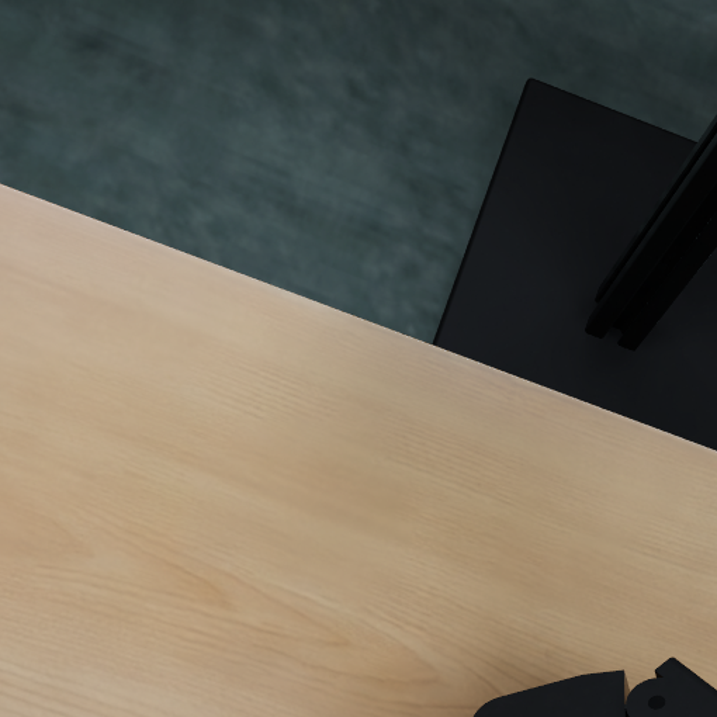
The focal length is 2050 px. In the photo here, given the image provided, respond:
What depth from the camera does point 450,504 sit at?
80.9 centimetres

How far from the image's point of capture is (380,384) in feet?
2.70

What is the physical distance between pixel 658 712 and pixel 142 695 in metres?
0.20

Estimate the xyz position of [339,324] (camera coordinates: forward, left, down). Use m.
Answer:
(0.829, 0.008, -0.014)

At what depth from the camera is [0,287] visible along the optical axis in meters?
0.81

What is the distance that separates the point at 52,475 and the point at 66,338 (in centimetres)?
5.7

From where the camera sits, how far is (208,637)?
0.78 metres

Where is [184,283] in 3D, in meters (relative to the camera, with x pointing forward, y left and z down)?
(0.825, 0.069, -0.030)

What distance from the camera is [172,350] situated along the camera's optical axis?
815 mm

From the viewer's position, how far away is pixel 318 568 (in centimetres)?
79.3

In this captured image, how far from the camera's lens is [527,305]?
1475mm

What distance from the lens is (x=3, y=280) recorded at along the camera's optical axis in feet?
2.68

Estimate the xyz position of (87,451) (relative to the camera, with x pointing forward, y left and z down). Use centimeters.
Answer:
(79.6, 10.5, 3.6)

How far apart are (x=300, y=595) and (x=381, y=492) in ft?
0.17

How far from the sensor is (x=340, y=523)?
0.80m
